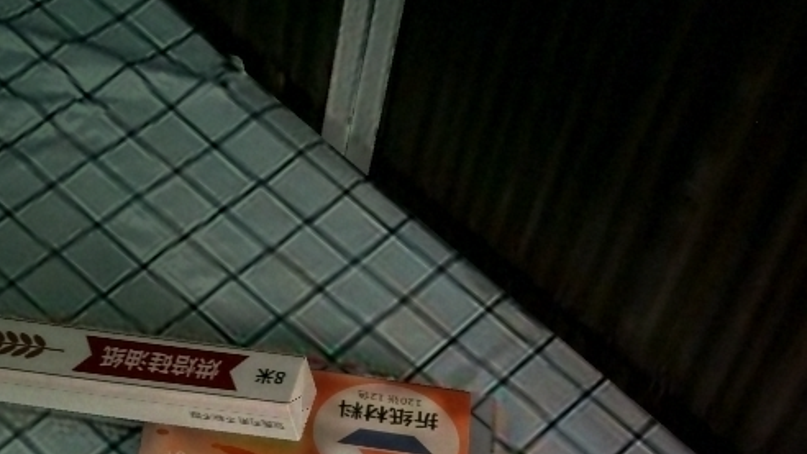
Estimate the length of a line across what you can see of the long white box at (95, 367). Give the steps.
True size ~ 5.4 cm
Edge pixels: (90, 412), (101, 329)
Apparent size = sqrt((101 - 90)**2 + (412 - 329)**2) = 84 px
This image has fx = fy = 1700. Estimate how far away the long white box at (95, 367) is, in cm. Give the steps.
Distance = focal length * true size / apparent size = 1700 * 5.4 / 84 = 109.3 cm
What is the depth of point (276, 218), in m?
1.257
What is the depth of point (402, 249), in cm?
126.4
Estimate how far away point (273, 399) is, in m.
1.046
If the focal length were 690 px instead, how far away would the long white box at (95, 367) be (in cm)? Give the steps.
Distance = focal length * true size / apparent size = 690 * 5.4 / 84 = 44.4 cm
